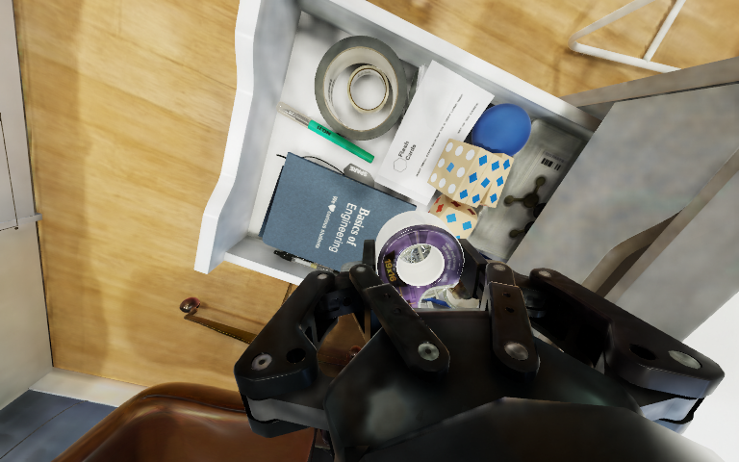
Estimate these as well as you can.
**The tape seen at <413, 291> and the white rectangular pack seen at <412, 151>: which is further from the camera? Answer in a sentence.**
The white rectangular pack is the more distant one.

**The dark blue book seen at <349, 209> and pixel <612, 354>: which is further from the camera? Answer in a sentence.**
The dark blue book seen at <349, 209> is the more distant one.

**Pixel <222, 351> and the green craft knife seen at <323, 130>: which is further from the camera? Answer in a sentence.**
Pixel <222, 351> is the more distant one.

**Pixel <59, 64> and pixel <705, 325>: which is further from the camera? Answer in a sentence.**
Pixel <59, 64> is the more distant one.

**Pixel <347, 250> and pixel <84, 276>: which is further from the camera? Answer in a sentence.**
Pixel <84, 276> is the more distant one.

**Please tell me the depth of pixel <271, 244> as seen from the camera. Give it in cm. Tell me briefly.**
Around 33.7cm.

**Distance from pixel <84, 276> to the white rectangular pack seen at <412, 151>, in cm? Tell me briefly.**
Roughly 139.5cm.

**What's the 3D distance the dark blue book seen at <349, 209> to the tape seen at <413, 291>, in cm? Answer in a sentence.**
It comes to 19.0cm.

